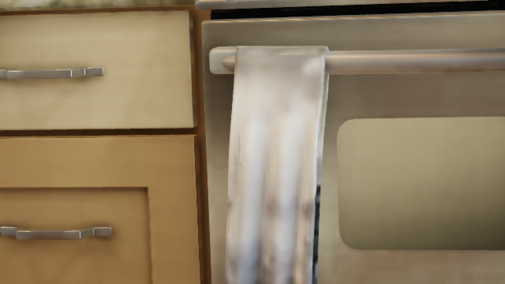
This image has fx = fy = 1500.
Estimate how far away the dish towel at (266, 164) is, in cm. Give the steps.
True span ~ 9.3 cm
Edges: (228, 162), (321, 167)
Span in the image = sqrt((321 - 228)**2 + (167 - 162)**2) = 93 px
Depth = focal length * true span / span in the image = 1500 * 9.3 / 93 = 150.0 cm
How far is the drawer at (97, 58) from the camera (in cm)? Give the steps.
True span ~ 12.8 cm
Edges: (97, 12), (98, 129)
Span in the image = sqrt((98 - 97)**2 + (129 - 12)**2) = 117 px
Depth = focal length * true span / span in the image = 1500 * 12.8 / 117 = 164.1 cm
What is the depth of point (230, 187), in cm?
150.1
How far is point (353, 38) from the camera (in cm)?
150.5
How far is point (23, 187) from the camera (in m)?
1.681
